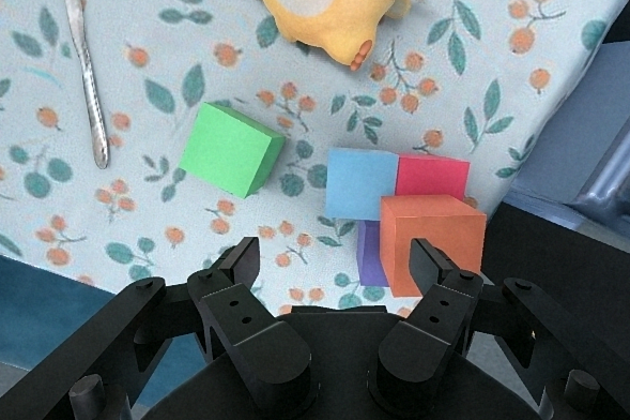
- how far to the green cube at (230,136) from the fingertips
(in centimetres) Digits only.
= 16.6
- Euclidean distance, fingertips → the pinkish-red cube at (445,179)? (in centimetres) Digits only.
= 16.1
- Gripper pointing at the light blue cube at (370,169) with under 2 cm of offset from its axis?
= no
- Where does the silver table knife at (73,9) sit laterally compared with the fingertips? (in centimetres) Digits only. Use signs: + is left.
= 28.4
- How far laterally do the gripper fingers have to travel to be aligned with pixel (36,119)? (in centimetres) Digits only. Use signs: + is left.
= 35.9
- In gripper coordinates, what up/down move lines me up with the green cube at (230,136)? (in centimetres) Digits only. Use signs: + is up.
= 6.4
